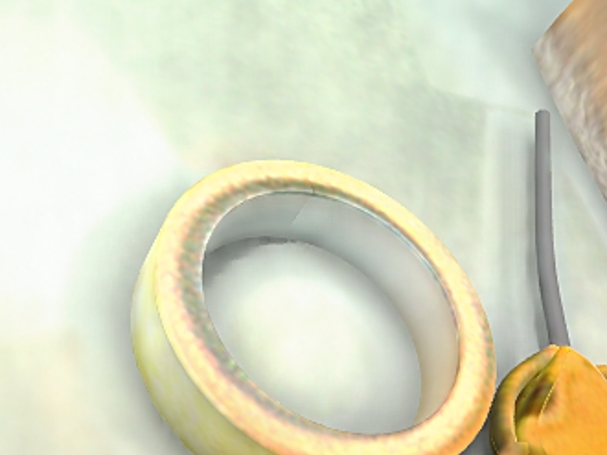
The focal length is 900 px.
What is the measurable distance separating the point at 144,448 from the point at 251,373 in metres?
0.037

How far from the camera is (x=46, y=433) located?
19.9cm

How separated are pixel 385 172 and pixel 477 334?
0.267ft

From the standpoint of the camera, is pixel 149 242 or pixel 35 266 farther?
pixel 149 242

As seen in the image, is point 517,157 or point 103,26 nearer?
point 103,26

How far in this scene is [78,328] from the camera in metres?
0.219

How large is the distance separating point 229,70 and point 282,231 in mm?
69

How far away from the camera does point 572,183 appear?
0.355m

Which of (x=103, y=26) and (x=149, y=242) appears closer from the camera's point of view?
(x=149, y=242)

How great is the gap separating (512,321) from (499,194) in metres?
0.058

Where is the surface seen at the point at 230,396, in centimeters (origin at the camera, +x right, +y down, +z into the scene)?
(-1.6, 3.8, 19.9)

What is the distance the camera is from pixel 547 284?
28.5 cm

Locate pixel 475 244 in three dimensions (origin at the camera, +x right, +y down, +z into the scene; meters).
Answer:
(0.059, 0.006, 0.305)

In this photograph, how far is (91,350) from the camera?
21.7 centimetres

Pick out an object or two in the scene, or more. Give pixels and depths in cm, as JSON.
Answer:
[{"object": "yellow air blow gun", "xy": [539, 408], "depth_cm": 24.1}, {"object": "yellow masking tape roll", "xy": [241, 448], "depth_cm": 19.9}]

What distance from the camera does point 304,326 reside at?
0.820 feet

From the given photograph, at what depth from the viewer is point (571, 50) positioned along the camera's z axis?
38.1 centimetres

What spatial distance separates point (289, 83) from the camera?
31.5 cm
